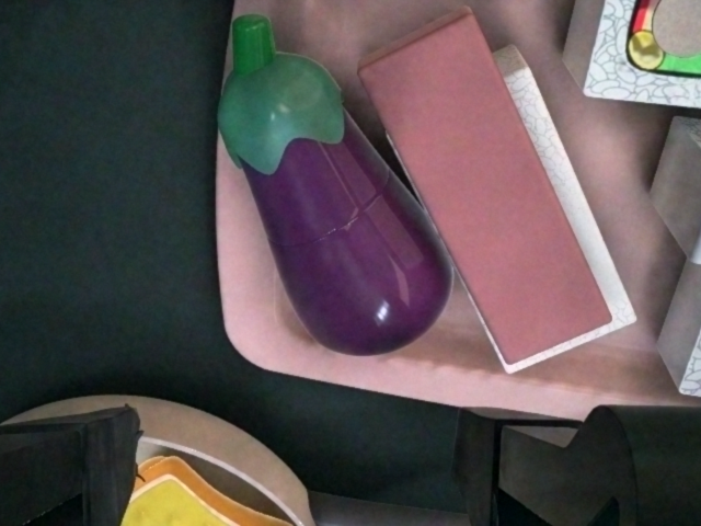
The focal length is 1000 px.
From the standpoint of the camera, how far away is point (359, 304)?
0.705ft

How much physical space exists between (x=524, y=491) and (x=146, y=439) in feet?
0.421

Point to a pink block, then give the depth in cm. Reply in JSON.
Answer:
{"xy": [433, 111], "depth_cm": 20.2}

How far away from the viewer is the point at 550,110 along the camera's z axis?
0.235m

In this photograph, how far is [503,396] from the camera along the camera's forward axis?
0.259 meters

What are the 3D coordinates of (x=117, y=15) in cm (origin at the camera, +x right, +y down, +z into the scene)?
(-5.3, -5.6, 22.8)

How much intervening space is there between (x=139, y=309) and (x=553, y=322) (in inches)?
4.28

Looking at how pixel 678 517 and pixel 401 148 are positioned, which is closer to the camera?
pixel 678 517

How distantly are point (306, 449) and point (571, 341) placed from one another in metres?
0.086

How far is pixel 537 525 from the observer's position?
0.148m

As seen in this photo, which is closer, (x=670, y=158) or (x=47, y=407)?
(x=670, y=158)

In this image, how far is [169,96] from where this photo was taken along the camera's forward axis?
0.777ft

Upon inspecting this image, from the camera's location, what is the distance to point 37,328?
26.6 centimetres

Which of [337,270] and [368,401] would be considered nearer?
[337,270]

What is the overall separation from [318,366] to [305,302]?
40 mm

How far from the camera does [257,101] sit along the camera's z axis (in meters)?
0.199

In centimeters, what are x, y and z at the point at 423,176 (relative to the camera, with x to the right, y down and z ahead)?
(1.5, -1.8, 20.8)

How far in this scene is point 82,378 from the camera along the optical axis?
10.73 inches

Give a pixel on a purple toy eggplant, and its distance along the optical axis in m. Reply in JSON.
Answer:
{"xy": [325, 205], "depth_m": 0.207}
